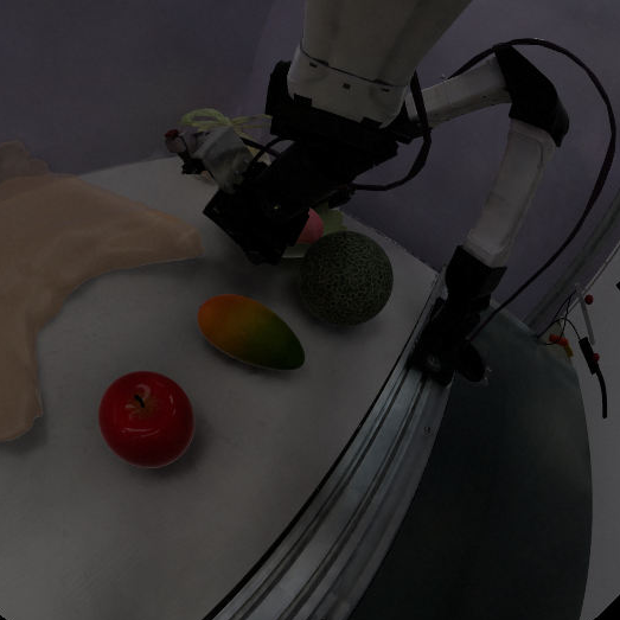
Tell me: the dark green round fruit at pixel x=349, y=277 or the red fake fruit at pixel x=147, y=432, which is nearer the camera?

The red fake fruit.

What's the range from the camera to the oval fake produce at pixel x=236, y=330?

28.2cm.

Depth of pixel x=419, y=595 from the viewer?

18.1cm.

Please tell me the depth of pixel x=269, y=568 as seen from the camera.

18.1cm.

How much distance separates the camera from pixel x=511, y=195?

30.3cm.

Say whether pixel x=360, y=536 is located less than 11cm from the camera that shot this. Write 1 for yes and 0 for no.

0

